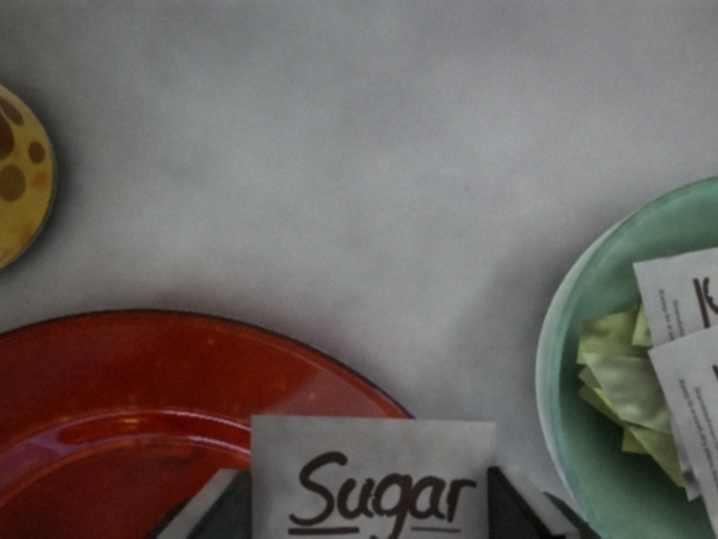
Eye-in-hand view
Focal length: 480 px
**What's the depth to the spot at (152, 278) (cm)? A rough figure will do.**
18cm

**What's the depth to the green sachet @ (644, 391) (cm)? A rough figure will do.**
14cm

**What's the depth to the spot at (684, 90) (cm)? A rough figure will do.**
18cm

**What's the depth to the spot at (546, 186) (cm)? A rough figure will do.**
18cm

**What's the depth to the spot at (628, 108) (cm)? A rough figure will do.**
18cm

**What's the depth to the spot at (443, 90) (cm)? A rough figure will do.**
19cm

